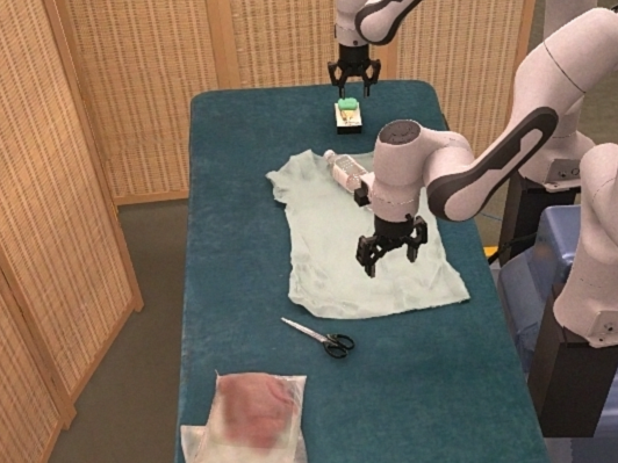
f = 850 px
How far into the scene is the bag at 243,445, counting from the camera? (in m) Number only.
=> 1.56
How far is the point at 570,145 to the point at 260,351? (in m) Number only.
=> 0.92
What's the distance from my viewpoint to the point at 150,145? (in m) Number only.
=> 3.09
How far off is the black handled scissors at 329,344 from whoever took this picture? (in m) Number only.
=> 1.79
